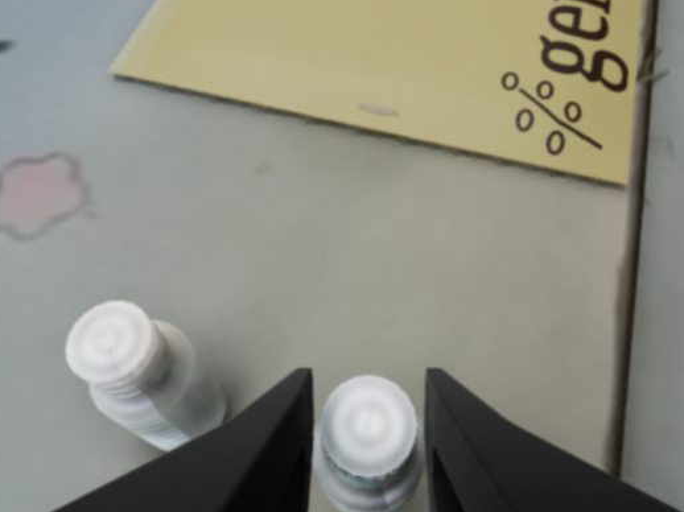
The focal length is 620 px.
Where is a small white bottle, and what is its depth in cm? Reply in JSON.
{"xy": [383, 436], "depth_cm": 10.9}
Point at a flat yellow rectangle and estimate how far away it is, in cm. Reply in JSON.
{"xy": [449, 9], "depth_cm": 25.1}
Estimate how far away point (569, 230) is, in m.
0.206
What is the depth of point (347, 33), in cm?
24.5
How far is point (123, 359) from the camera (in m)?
0.126
